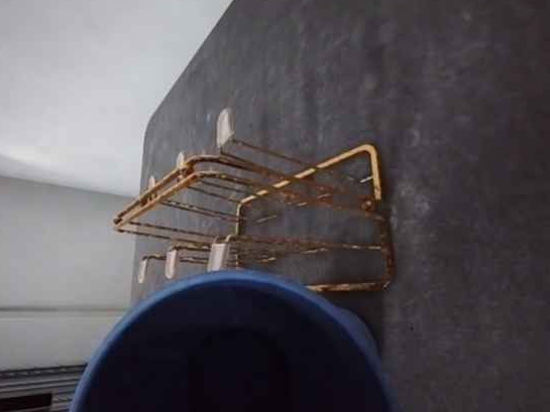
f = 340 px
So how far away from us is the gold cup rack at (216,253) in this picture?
It's about 23.1 centimetres away.

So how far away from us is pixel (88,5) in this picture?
It's about 61.3 centimetres away.

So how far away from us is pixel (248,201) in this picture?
It's about 47.6 centimetres away.

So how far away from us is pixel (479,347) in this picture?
It's about 23.4 centimetres away.

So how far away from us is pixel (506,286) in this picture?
It's about 22.8 centimetres away.

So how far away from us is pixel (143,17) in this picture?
It's about 65.2 centimetres away.

